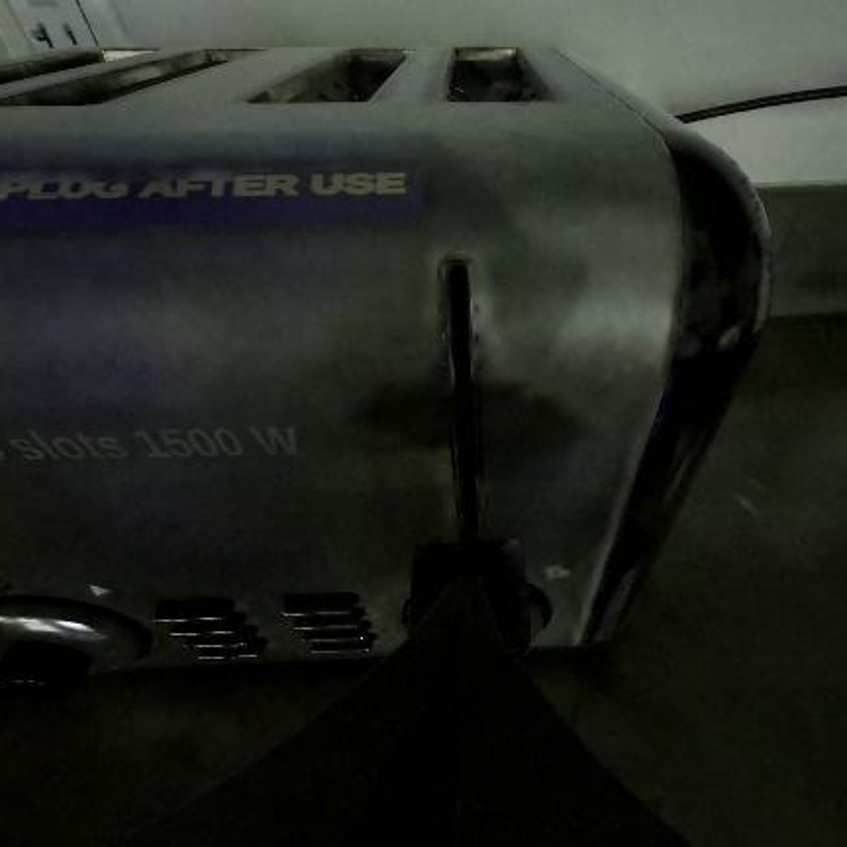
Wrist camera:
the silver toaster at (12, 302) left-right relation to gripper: left
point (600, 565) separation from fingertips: 4.8 cm
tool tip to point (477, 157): 9.6 cm
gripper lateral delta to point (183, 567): left: 8.3 cm
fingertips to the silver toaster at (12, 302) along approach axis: 1.2 cm
